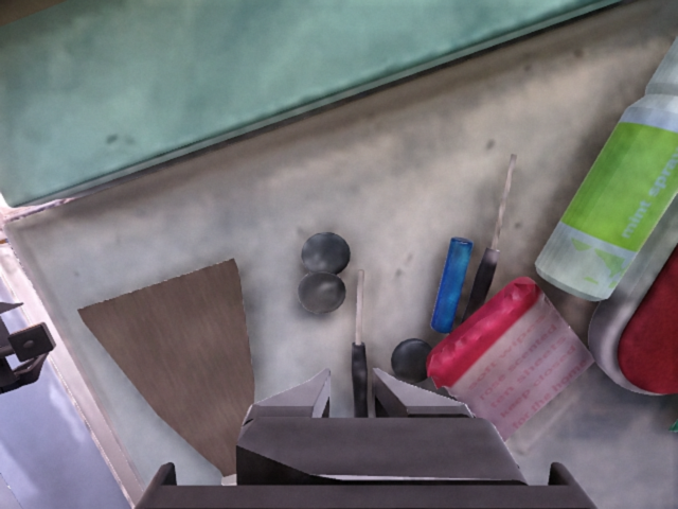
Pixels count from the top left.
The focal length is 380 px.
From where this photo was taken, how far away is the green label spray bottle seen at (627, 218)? Looks like 0.140 metres.
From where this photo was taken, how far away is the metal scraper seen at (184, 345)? Looks like 0.176 metres.
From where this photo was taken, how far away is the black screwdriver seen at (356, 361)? Looks like 0.180 metres.
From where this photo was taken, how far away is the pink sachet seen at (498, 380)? Looks like 0.177 metres.
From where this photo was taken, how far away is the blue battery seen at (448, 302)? Looks like 0.168 metres.
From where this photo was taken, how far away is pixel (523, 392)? Looks like 0.185 metres.
